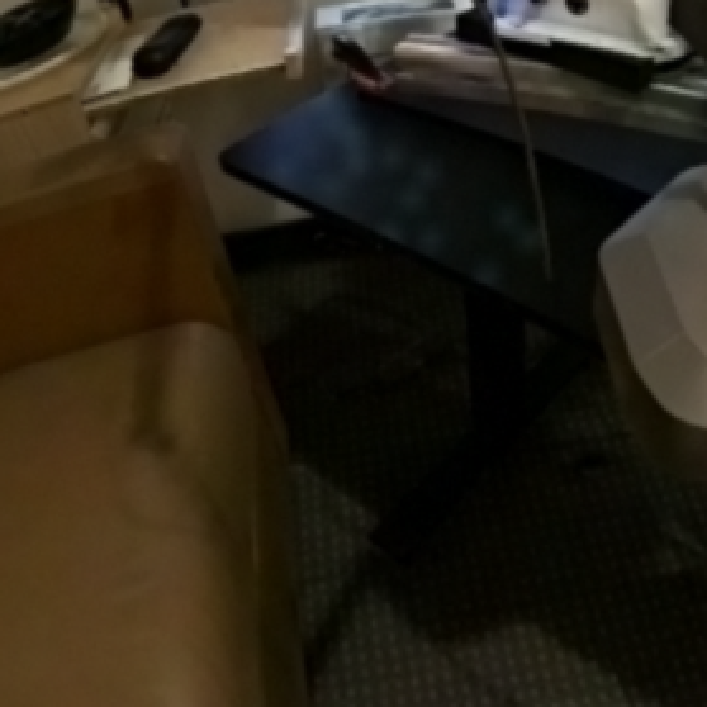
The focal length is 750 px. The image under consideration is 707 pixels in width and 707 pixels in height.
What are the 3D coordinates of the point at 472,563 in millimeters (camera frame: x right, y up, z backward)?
(190, -342, -1181)

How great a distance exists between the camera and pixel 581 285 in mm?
524

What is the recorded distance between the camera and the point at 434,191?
0.631 m

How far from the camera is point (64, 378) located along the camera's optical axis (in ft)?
3.214

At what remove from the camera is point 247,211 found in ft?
5.568

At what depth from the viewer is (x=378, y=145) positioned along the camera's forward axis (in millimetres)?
699

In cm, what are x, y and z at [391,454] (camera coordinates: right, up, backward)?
(6.9, -18.4, -136.5)

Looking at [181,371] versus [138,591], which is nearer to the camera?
[138,591]

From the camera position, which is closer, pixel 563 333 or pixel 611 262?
pixel 611 262

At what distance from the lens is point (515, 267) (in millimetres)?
547

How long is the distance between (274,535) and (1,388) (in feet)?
1.485

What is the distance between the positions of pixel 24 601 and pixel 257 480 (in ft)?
1.228

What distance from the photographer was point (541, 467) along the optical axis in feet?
4.230

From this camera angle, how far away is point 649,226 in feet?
1.337

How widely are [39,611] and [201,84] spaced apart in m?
0.694

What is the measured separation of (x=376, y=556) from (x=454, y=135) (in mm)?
760

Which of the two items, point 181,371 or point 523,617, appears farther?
point 523,617
